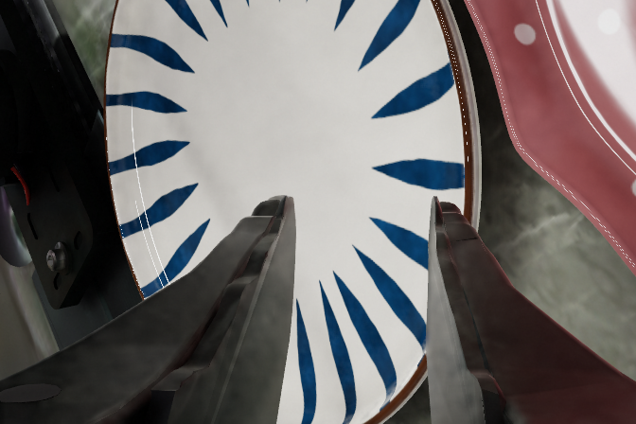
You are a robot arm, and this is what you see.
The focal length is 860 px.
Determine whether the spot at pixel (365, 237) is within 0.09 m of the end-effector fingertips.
nope
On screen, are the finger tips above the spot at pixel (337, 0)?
nope
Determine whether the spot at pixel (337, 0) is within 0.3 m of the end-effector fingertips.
yep
